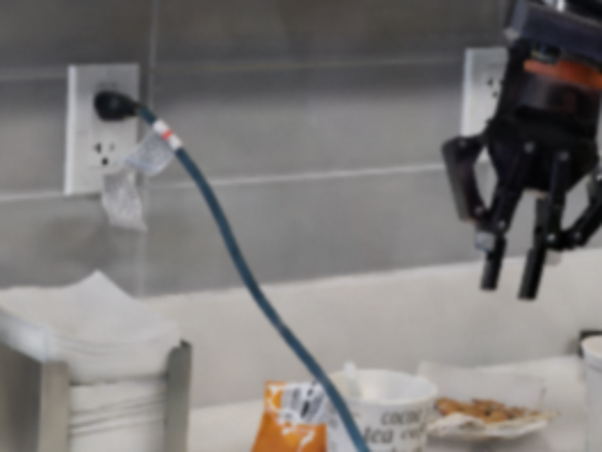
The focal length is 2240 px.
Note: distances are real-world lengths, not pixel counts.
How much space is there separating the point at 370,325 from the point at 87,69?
1.327 ft

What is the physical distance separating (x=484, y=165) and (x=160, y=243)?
14.86 inches

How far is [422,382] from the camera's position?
1.735 m

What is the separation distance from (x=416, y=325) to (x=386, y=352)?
0.137 ft

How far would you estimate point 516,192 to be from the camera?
1.547 m

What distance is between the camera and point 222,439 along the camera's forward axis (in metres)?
1.941

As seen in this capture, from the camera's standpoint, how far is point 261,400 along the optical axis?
2066 millimetres

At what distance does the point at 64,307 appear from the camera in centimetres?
184.6

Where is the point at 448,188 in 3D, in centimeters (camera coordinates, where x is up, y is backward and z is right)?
(3.7, -217.9, 14.3)

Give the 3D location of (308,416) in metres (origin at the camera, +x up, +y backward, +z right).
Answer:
(-0.155, -1.832, 0.007)

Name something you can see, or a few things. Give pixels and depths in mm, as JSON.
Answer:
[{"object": "napkin holder", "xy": [12, 428], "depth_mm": 1775}]

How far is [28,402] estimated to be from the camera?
5.749 ft

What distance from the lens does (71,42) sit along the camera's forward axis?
6.227 ft

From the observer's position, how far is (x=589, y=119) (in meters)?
1.552
